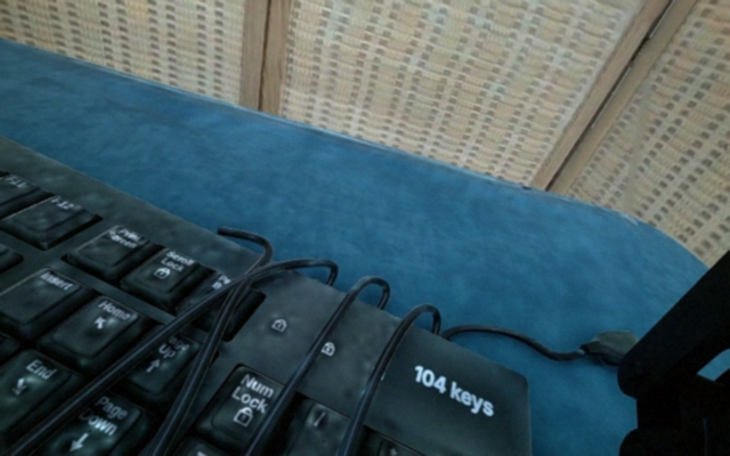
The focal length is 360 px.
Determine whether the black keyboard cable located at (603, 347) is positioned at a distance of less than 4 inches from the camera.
No
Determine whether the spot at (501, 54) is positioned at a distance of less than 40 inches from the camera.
Yes
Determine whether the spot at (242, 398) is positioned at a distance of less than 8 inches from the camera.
Yes
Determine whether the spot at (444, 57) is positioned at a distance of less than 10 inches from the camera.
No
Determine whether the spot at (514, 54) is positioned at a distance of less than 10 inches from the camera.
No
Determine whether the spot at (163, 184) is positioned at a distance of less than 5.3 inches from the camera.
No
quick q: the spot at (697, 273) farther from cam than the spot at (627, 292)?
Yes
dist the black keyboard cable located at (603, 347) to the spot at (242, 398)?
6.0 inches
